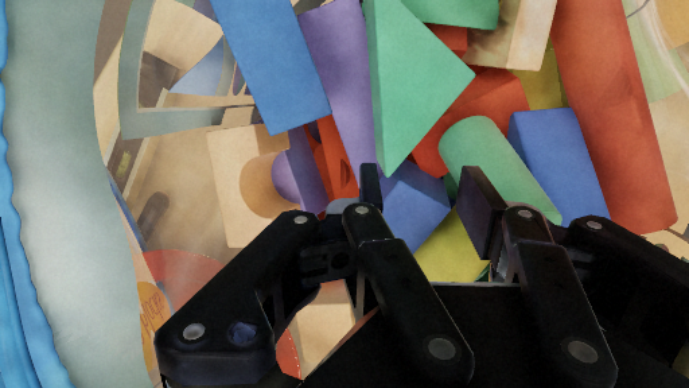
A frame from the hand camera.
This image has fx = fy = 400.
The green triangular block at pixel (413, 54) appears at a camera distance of 209 millimeters.
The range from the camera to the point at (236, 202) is 253 millimeters.
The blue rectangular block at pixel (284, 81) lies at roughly 207 millimeters from the camera.
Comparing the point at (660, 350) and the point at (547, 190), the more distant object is the point at (547, 190).
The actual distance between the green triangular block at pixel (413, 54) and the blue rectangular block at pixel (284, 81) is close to 68 millimeters.
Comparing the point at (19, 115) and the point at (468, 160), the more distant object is the point at (468, 160).
